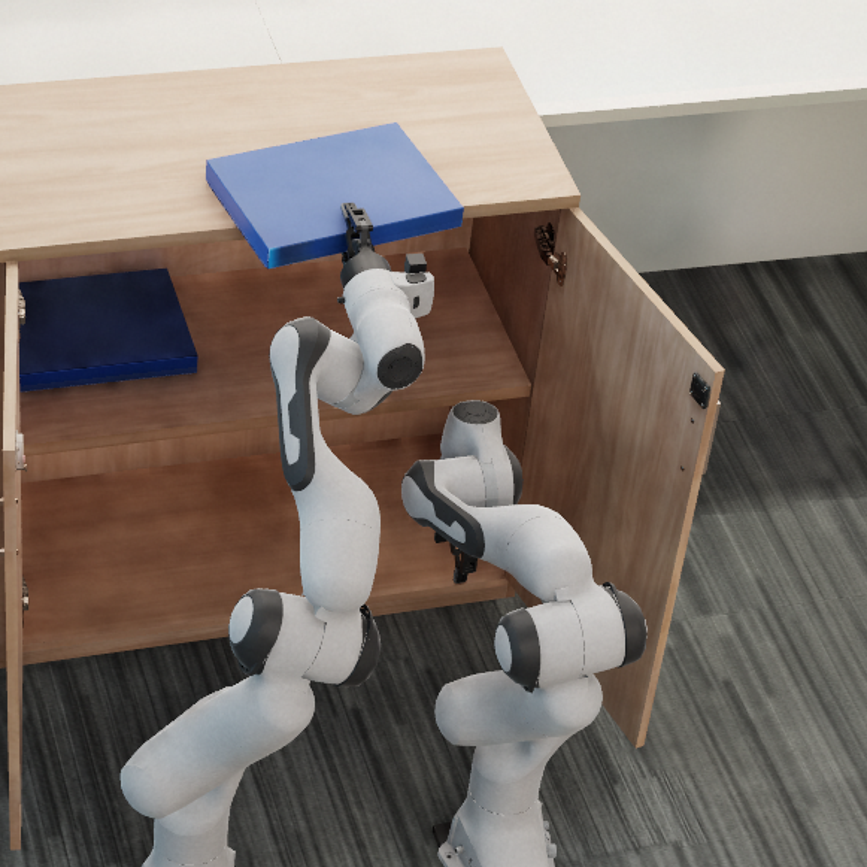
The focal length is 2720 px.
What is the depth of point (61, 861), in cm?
426.6
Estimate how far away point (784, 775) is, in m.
4.599
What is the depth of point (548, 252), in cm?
431.0
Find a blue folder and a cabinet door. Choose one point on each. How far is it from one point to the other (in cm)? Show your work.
Blue folder: at (300, 193), depth ≈ 405.6 cm
Cabinet door: at (17, 464), depth ≈ 370.9 cm
Gap in the image plane ≈ 54.6 cm
Depth gap = 405.6 - 370.9 = 34.7 cm
Straight-line distance = √(gap in the image plane² + depth gap²) = √(54.6² + 34.7²) = 64.7 cm
